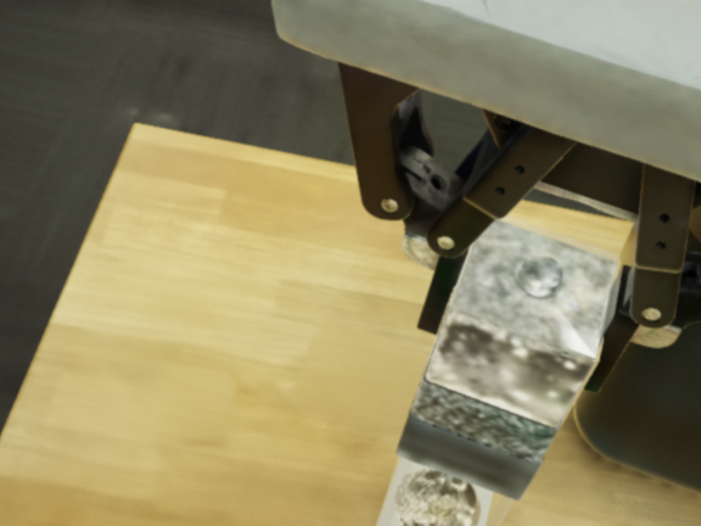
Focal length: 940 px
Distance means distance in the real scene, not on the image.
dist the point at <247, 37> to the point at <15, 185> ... 22 inches
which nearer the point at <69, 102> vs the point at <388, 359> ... The point at <388, 359>
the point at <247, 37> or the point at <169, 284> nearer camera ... The point at <169, 284>
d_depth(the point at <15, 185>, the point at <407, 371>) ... 40 inches
